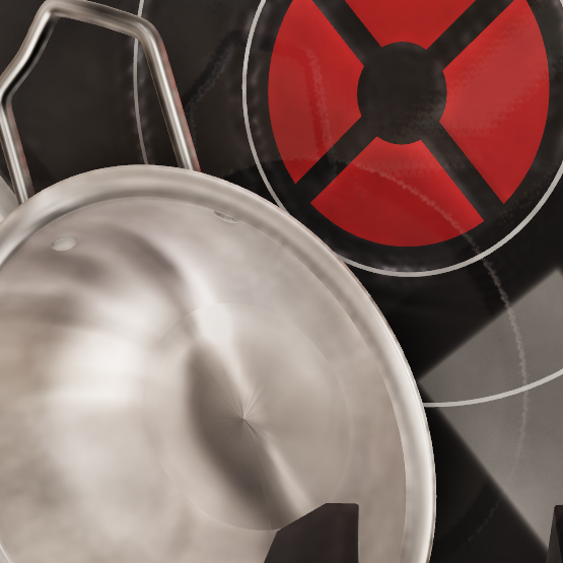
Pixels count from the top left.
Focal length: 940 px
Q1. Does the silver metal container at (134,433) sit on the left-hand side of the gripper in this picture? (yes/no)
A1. yes

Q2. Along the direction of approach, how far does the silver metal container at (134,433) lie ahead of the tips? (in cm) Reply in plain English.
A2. The fingertips would draw even with the silver metal container at (134,433) after a forward move of 5.5 cm.

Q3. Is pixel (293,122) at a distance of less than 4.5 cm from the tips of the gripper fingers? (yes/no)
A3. no

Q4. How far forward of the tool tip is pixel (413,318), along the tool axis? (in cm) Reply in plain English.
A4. Along the gripper's pointing direction, pixel (413,318) lies ahead of the fingertips by 4.9 cm.

